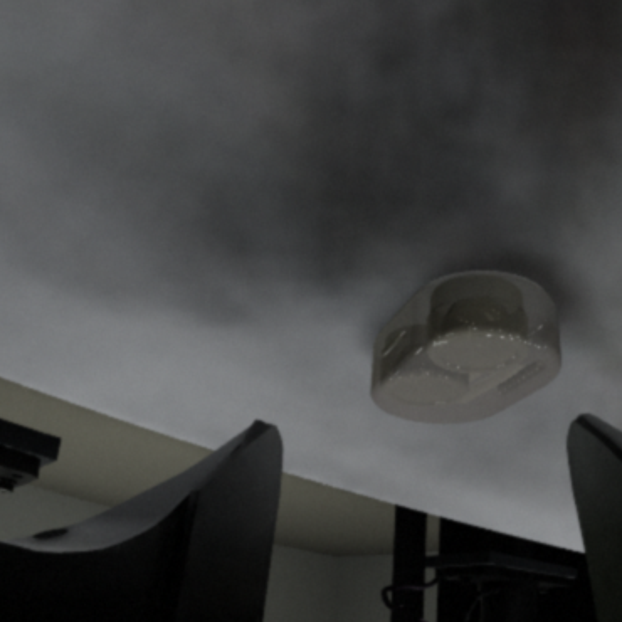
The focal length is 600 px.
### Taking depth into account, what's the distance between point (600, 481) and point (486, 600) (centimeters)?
55.4 cm.

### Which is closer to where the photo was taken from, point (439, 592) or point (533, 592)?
Point (533, 592).

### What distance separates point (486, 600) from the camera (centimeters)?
57.2 cm.

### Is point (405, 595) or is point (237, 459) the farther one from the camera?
Point (405, 595).

